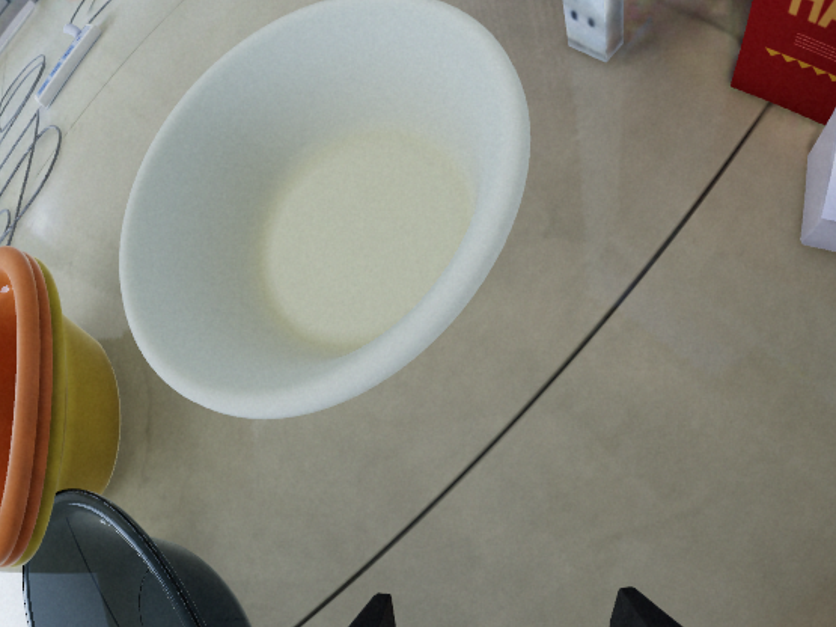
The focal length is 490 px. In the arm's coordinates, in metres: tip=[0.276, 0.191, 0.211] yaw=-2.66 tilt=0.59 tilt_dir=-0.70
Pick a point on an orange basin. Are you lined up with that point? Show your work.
Orange basin: pixel (47, 347)
Spot straight below the gripper: (562, 499)
Gap right in the picture ~ -0.351 m
Gap up in the picture ~ 0.074 m
Picture right, in the arm's axes = (cos(yaw), sin(yaw)) = (cos(-2.66), sin(-2.66)) = (-0.886, -0.463)
Picture up, in the arm's axes = (-sin(yaw), cos(yaw)) = (0.463, -0.886)
Move = gap right * picture right + gap up * picture up = -0.351 * (-0.886, -0.463) + 0.074 * (0.463, -0.886) = (0.345, 0.097) m
Goal = tip + move = (0.276, 0.191) + (0.345, 0.097) = (0.621, 0.288) m
Distance to move = sqrt(0.345**2 + 0.097**2) = 0.358 m
Lined up (within 0.02 m)? 0.358 >= 0.02, so no
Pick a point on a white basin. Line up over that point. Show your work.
White basin: pixel (305, 216)
Spot straight below the gripper: (562, 499)
Gap right in the picture ~ -0.197 m
Gap up in the picture ~ 0.212 m
Picture right, in the arm's axes = (cos(yaw), sin(yaw)) = (cos(-2.66), sin(-2.66)) = (-0.886, -0.463)
Picture up, in the arm's axes = (-sin(yaw), cos(yaw)) = (0.463, -0.886)
Move = gap right * picture right + gap up * picture up = -0.197 * (-0.886, -0.463) + 0.212 * (0.463, -0.886) = (0.273, -0.097) m
Goal = tip + move = (0.276, 0.191) + (0.273, -0.097) = (0.549, 0.094) m
Distance to move = sqrt(0.273**2 + (-0.097)**2) = 0.290 m
Lined up already (within 0.02 m)? 0.290 >= 0.02, so no
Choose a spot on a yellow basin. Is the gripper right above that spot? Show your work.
Yellow basin: pixel (88, 422)
Spot straight below the gripper: (562, 499)
Gap right in the picture ~ -0.381 m
Gap up in the picture ~ 0.022 m
Picture right, in the arm's axes = (cos(yaw), sin(yaw)) = (cos(-2.66), sin(-2.66)) = (-0.886, -0.463)
Picture up, in the arm's axes = (-sin(yaw), cos(yaw)) = (0.463, -0.886)
Move = gap right * picture right + gap up * picture up = -0.381 * (-0.886, -0.463) + 0.022 * (0.463, -0.886) = (0.348, 0.157) m
Goal = tip + move = (0.276, 0.191) + (0.348, 0.157) = (0.624, 0.348) m
Distance to move = sqrt(0.348**2 + 0.157**2) = 0.382 m
Lined up (within 0.02 m)? 0.382 >= 0.02, so no
